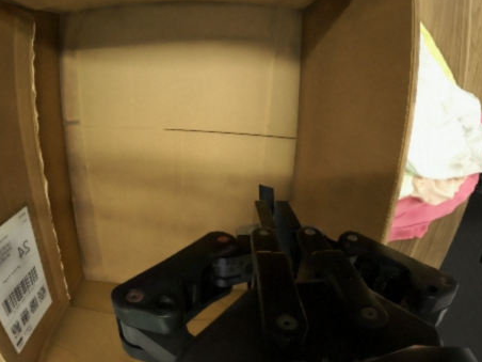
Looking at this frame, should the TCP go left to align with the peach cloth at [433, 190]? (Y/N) N.
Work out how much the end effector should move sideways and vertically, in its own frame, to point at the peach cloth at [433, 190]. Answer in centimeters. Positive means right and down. (28.5, 4.8)
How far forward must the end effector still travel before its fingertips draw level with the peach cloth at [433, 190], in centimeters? 16.7
